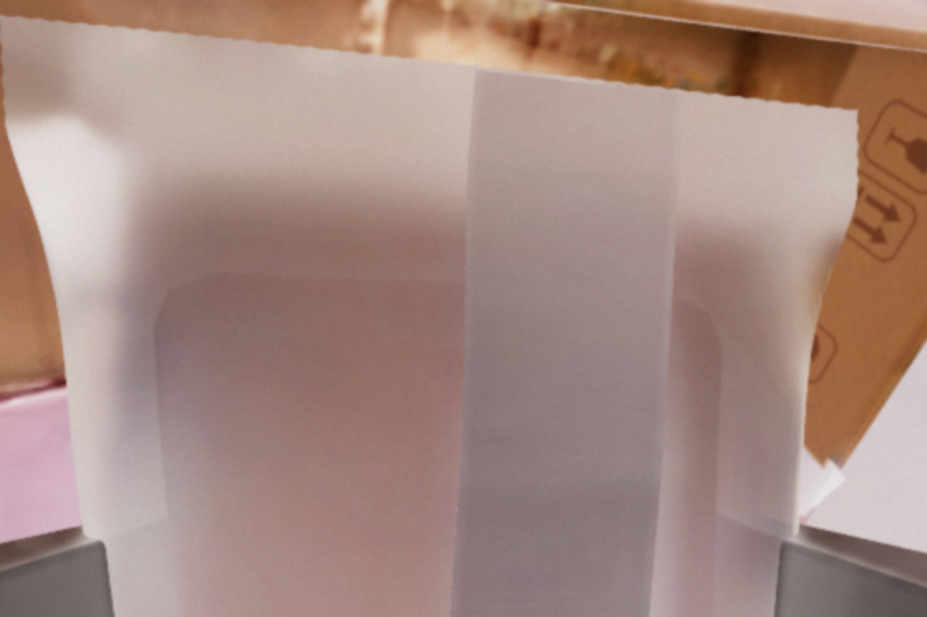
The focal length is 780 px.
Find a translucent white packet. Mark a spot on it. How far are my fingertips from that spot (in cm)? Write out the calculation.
Where the fingertips would meet: pixel (452, 539), depth ≈ 9.1 cm
Translucent white packet: pixel (536, 442), depth ≈ 6.3 cm
Ahead = object depth − fingertip depth = 6.3 − 9.1 = -2.8 cm
Right of the fingertips ≈ 0.7 cm
Down from the fingertips ≈ -1.5 cm
Total distance = √(ahead² + right² + down²) = √((-2.8)² + 0.7² + (-1.5)²) = 3.3 cm
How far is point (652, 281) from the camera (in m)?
0.068
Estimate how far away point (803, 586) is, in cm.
6.6
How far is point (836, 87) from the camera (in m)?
0.229
